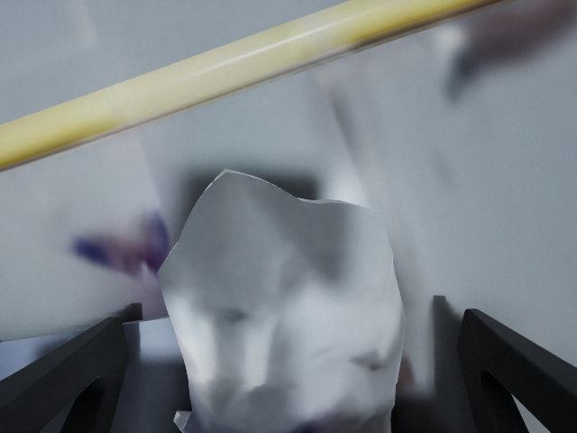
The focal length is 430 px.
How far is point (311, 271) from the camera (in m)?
0.096
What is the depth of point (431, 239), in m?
0.130
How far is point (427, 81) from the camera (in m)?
0.131
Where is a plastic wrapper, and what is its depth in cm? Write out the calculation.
Pixel: (319, 279)
Edges: (164, 300), (401, 300)
Apparent span = 401 - 164 = 237 px
Actual span ~ 5.7 cm
Depth = focal length * actual span / apparent span = 430 * 5.7 / 237 = 10.3 cm
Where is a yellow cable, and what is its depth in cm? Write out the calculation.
Pixel: (159, 87)
Edges: (242, 38), (259, 87)
Apparent span = sqrt((259 - 242)**2 + (87 - 38)**2) = 52 px
Actual span ~ 1.4 cm
Depth = focal length * actual span / apparent span = 430 * 1.4 / 52 = 11.6 cm
